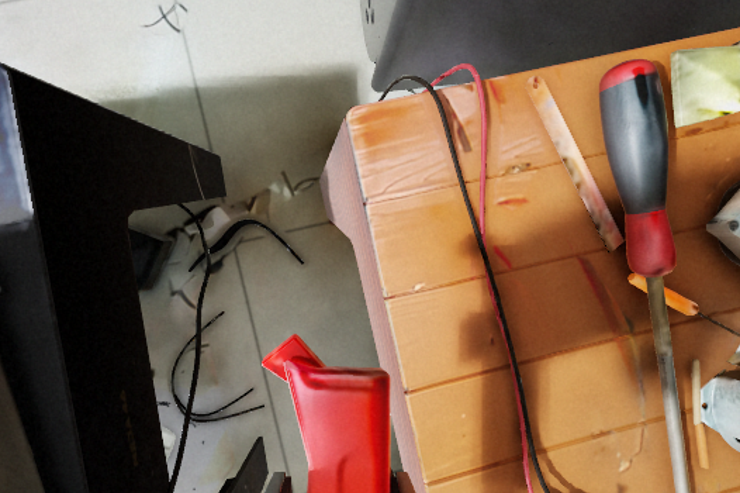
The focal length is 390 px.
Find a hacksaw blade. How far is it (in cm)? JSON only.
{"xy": [595, 210], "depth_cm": 23.6}
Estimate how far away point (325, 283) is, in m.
0.588
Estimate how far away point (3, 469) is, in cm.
19.3
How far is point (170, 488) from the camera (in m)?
0.293
